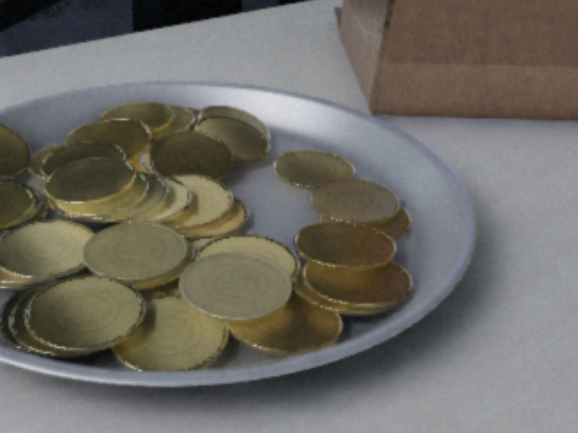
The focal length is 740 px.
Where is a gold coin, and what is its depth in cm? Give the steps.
Pixel: (361, 244)
Endpoints: (293, 245), (395, 245)
Size in the image = 395 − 293 = 102 px
Real size ≈ 3.4 cm
Distance = focal length × real size ÷ size in the image = 740 × 3.4 ÷ 102 = 24.7 cm
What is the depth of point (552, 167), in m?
0.317
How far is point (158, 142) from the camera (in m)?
0.301
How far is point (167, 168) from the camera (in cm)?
29.0
